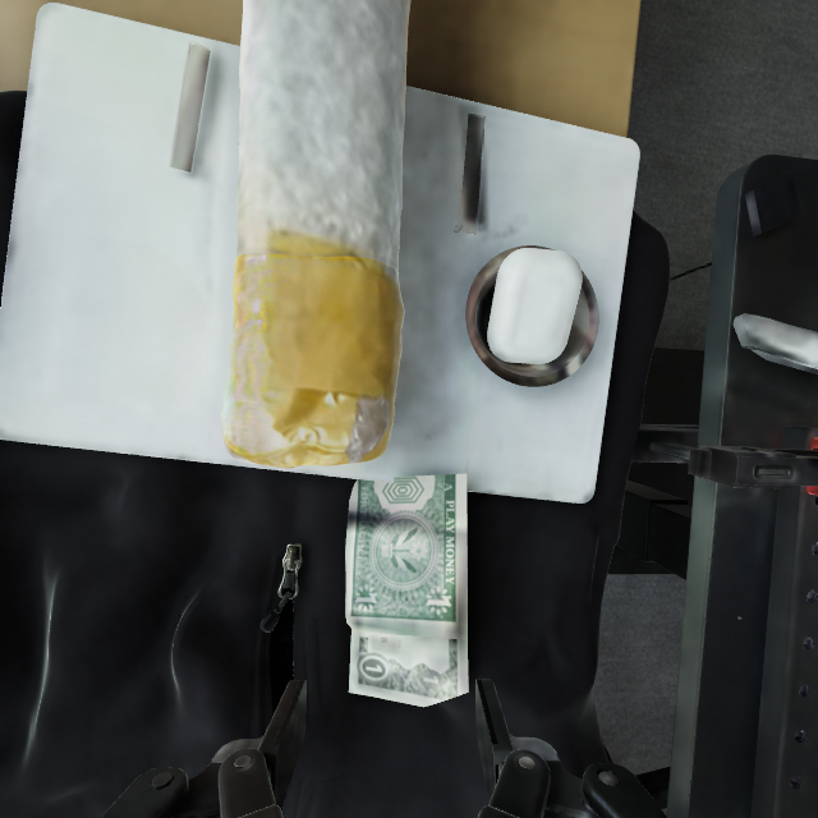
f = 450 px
| Wrist image vertical direction from the gripper's centerline for point (157, 77) | Up. |
| the dollar bills seen at (398, 640) ahead of fingertips along the gripper's pointing direction | 2.6 inches. |
| point (698, 809) z distance from camera | 9.8 inches. |
